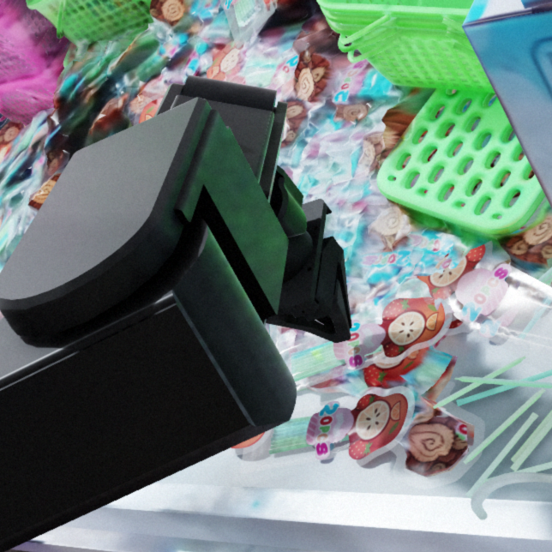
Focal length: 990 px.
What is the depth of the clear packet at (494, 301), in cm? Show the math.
Actual size ≈ 5.8 cm
Edge pixels: (476, 331), (515, 268)
Size in the image = √((515 - 476)² + (331 - 268)²) = 74 px
Depth = focal length · actual size / size in the image = 990 · 5.8 / 74 = 77.6 cm
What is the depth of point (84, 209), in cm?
42.8
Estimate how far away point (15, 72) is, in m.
1.386
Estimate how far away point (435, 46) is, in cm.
79.3
